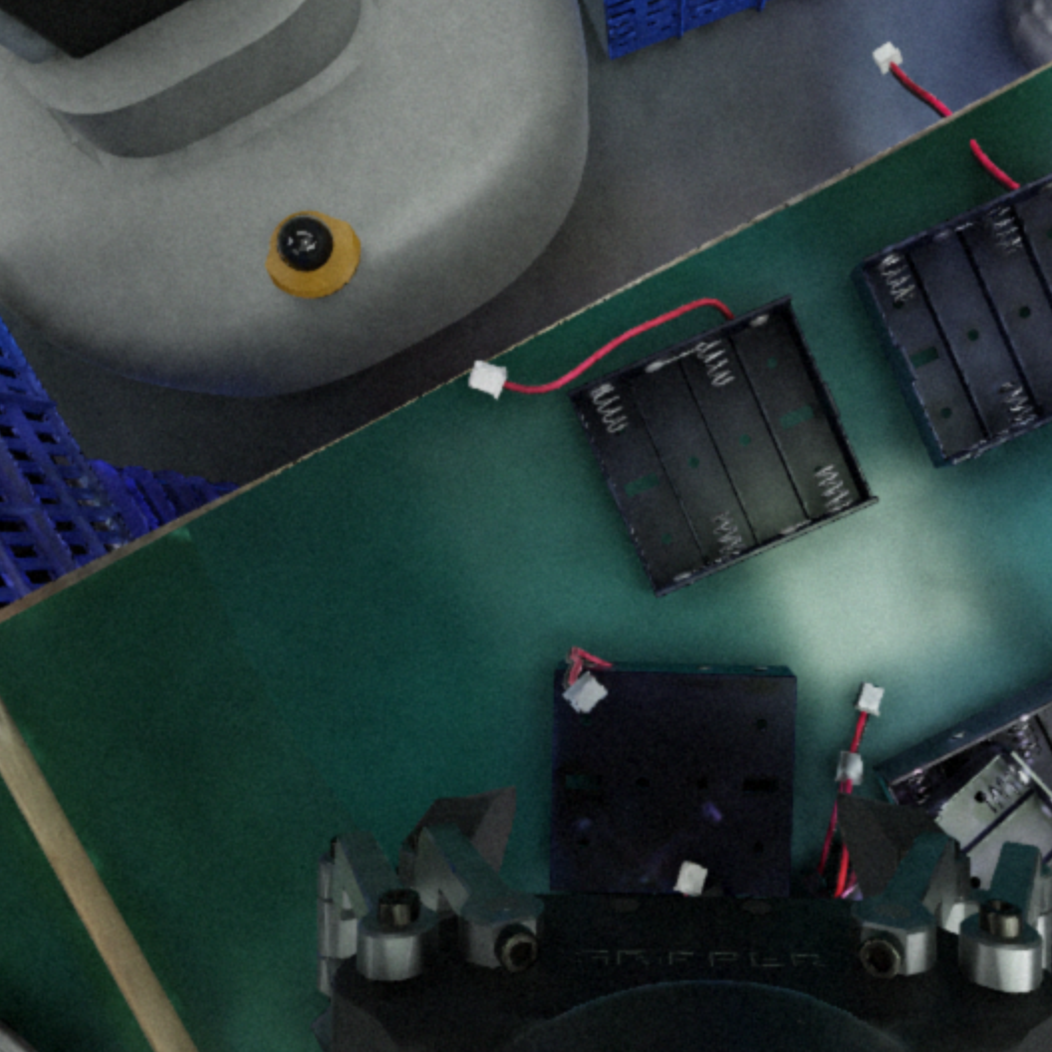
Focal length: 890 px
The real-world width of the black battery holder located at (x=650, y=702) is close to 6 cm.
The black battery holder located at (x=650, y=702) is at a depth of 23 cm.
